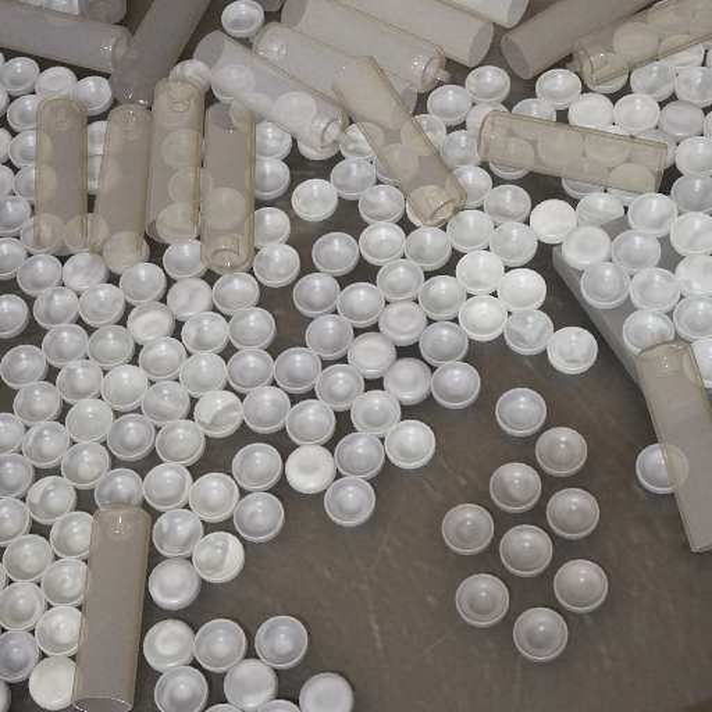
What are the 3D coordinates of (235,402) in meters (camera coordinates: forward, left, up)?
(0.415, 0.031, -0.012)

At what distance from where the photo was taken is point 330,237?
0.436m

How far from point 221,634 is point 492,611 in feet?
0.216

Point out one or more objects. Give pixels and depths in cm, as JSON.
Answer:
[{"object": "white cap", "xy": [488, 312], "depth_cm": 42.1}]

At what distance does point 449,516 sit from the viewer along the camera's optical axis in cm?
39.2

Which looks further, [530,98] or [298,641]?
[530,98]

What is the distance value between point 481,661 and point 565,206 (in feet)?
0.422

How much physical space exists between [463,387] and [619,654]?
0.080 metres

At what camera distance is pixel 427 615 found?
0.383m

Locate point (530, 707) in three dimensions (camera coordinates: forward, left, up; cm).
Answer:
(36.9, -4.1, -8.2)

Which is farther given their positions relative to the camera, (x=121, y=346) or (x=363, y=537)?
(x=121, y=346)

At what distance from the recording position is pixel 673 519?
38.8cm

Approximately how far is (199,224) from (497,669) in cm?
15.1

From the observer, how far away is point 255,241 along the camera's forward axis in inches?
17.29

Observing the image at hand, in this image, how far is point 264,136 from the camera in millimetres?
458

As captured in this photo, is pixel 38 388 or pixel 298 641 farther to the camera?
pixel 38 388

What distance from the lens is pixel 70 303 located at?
43.7 centimetres

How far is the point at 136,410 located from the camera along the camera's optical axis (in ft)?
1.379
